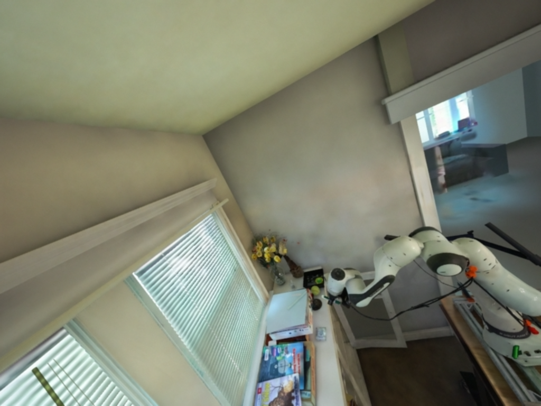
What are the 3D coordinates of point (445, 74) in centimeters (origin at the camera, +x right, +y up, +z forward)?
(101.7, 74.9, 100.9)

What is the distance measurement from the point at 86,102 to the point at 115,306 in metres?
0.632

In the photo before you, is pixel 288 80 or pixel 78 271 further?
pixel 288 80

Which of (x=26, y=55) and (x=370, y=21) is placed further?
(x=370, y=21)

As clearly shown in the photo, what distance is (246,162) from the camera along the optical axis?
55.30 inches

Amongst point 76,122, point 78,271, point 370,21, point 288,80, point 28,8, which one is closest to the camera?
point 28,8

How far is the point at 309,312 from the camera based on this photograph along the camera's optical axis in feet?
3.509

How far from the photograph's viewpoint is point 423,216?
4.326ft

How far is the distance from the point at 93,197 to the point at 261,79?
91.0cm

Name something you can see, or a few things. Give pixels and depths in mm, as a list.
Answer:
- blue picture book [287,365]: 915 mm
- black tray [317,272]: 1490 mm
- pale blue-grey sheet [281,306]: 1184 mm

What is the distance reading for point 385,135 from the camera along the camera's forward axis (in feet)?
3.992

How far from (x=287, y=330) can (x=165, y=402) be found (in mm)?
656

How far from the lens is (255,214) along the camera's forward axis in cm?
153.9

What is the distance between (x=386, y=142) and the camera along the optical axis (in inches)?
48.36

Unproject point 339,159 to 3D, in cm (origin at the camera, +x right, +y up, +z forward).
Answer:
(51.6, 32.6, 129.7)

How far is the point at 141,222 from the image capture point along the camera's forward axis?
67.3 centimetres

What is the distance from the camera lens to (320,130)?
1.256 m

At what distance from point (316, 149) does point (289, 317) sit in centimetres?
115.8
